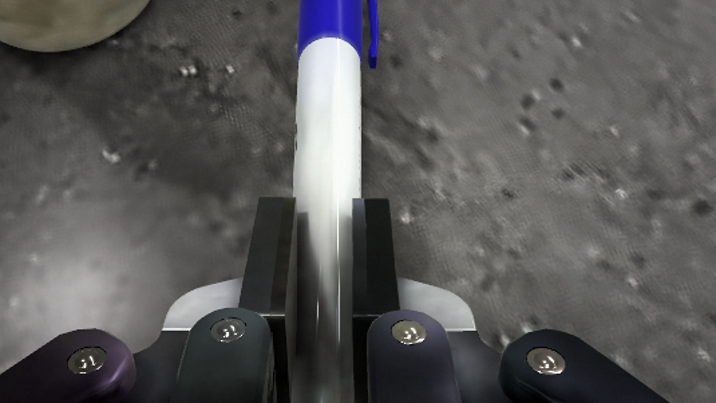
- 3D distance between the surface at x=7, y=51 and the surface at x=90, y=162: 52 millimeters
- 3D distance between the surface at x=596, y=311 and the surface at x=430, y=150: 65 millimeters
- 3D distance between the surface at x=226, y=272 and the surface at x=119, y=193: 41 millimeters
- the surface at x=90, y=162 camera range: 201 millimeters
- the surface at x=226, y=272 z distance from camera: 188 millimeters
